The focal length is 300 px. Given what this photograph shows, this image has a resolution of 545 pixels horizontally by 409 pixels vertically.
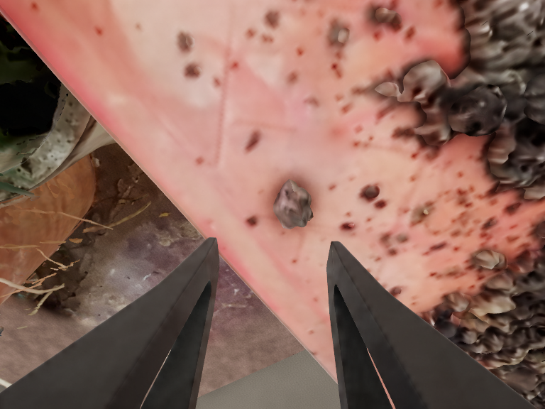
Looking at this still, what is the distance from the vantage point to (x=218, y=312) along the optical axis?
1165mm

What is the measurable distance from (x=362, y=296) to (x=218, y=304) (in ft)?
3.800

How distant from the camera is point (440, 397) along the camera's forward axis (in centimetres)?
4.5

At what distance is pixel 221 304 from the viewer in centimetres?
114.6

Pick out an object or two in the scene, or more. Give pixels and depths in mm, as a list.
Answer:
- soil clod [292,212]: 136 mm

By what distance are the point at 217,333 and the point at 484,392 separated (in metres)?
1.297

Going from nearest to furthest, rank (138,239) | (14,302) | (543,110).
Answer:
(543,110)
(138,239)
(14,302)

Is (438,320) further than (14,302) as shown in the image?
No

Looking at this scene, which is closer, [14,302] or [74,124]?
[74,124]

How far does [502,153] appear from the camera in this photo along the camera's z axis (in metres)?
0.128

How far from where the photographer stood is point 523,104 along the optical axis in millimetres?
116

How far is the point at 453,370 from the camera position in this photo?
1.95 inches

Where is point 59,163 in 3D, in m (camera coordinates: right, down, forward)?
(-0.233, -0.045, 0.326)

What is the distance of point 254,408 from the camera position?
4.672ft

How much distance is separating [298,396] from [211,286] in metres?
1.537

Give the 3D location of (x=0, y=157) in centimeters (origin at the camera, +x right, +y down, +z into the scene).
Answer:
(-38.9, -6.7, 42.7)

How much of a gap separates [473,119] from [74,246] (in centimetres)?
123.8

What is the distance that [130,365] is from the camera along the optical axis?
0.160ft
